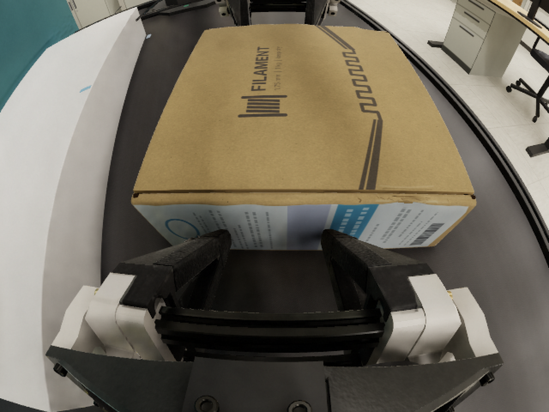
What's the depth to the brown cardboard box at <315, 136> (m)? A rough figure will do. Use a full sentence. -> The distance from the camera to the brown cardboard box at <315, 136> is 0.15 m.
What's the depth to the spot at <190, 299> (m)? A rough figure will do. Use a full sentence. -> The distance from the camera to the spot at <190, 299> is 0.12 m.
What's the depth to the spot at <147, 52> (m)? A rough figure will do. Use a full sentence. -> The distance from the camera to the spot at <147, 52> is 0.35 m.
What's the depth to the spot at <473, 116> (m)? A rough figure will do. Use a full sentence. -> The distance from the camera to the spot at <473, 116> is 0.25 m.
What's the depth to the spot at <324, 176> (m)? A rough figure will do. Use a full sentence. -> The distance from the camera to the spot at <324, 176> is 0.13 m.
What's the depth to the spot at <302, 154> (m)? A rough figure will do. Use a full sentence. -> The distance from the camera to the spot at <302, 154> is 0.14 m.
